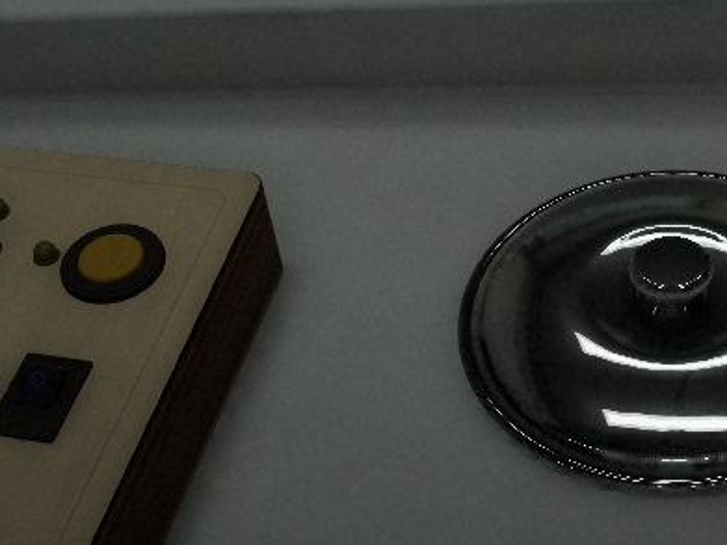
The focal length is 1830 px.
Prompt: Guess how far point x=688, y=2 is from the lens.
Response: 43.9 cm

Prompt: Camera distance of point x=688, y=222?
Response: 40.8 cm

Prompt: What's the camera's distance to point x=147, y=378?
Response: 37.2 cm

